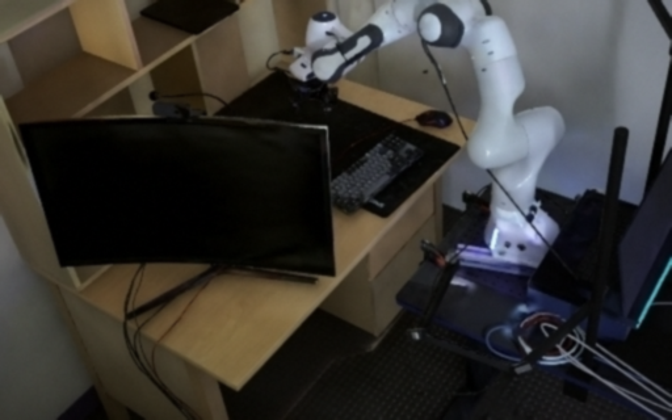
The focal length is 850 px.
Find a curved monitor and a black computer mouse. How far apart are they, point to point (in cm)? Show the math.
Curved monitor: at (261, 185), depth: about 201.1 cm
Black computer mouse: at (436, 121), depth: about 273.5 cm
Offset across the image: about 55.0 cm
Depth offset = 273.5 - 201.1 = 72.4 cm
Total distance = sqrt(offset across the image^2 + depth offset^2) = sqrt(55.0^2 + 72.4^2) = 90.9 cm
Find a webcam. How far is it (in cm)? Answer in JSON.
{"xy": [173, 112], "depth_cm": 192.8}
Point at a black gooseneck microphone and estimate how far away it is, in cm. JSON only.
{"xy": [152, 96], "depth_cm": 257.2}
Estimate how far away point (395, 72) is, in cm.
331.5
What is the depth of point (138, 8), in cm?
252.7
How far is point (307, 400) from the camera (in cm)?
291.6
